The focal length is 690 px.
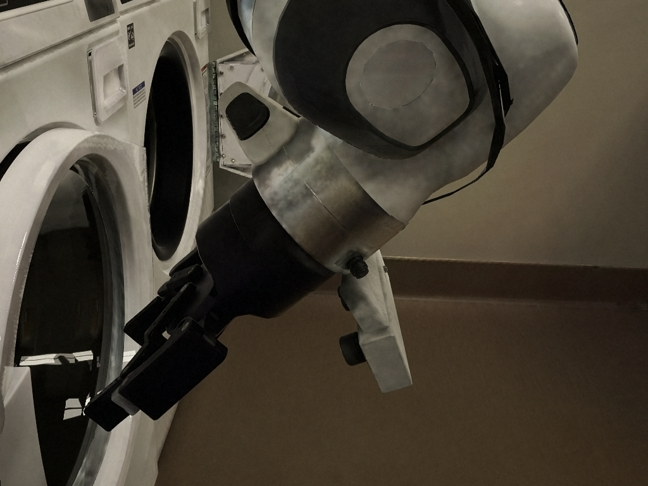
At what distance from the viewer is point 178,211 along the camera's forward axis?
5.139 feet

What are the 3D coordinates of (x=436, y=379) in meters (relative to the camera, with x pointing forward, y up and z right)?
(1.703, -0.338, 0.280)

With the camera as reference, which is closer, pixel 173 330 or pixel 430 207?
pixel 173 330

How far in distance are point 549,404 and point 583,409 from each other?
7.8cm

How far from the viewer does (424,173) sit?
362mm

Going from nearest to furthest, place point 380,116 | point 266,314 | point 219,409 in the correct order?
1. point 380,116
2. point 266,314
3. point 219,409

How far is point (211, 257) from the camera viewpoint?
391 mm

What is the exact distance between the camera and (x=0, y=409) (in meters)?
0.341

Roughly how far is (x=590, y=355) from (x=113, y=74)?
4.706 ft

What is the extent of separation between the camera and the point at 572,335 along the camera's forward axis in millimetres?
1918

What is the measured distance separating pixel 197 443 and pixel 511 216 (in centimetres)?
107.1

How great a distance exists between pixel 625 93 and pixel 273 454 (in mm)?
1283

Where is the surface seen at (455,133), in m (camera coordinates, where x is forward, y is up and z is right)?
(0.345, 0.055, 0.066)

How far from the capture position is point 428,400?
1.623m

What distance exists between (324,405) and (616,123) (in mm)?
1077

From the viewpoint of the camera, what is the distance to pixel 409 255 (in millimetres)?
2016

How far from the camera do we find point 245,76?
1.669 metres

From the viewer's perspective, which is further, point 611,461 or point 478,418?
point 478,418

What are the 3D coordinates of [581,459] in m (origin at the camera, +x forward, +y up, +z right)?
(1.462, -0.459, 0.547)

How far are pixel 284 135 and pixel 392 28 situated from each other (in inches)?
4.73

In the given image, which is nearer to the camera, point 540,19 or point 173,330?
point 540,19

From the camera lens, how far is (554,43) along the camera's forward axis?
33.2 cm

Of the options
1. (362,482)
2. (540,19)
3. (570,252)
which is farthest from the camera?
(570,252)
